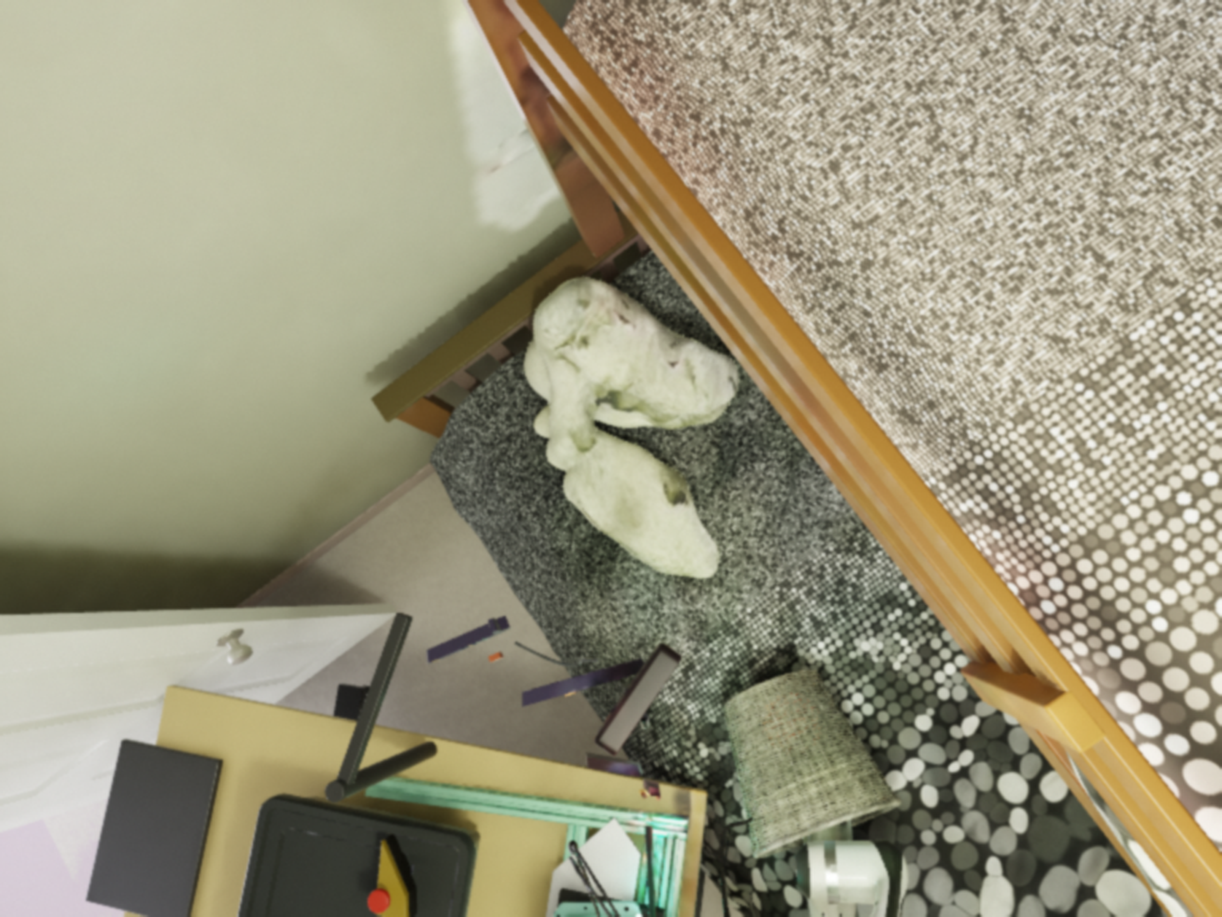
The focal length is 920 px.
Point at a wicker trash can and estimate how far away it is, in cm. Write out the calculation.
Pixel: (772, 842)
Edge pixels: (771, 678), (827, 827)
Span in pixels = √((827 − 771)² + (827 − 678)²) = 159 px
Real span ≈ 26.9 cm
Distance from the camera = focal length × real span ÷ span in pixels = 920 × 26.9 ÷ 159 = 155.6 cm
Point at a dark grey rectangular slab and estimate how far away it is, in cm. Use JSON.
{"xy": [156, 796], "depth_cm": 196.2}
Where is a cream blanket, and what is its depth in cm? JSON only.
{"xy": [607, 481], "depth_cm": 187.3}
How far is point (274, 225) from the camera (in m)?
1.430
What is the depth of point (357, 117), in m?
1.340
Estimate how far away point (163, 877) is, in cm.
193.3
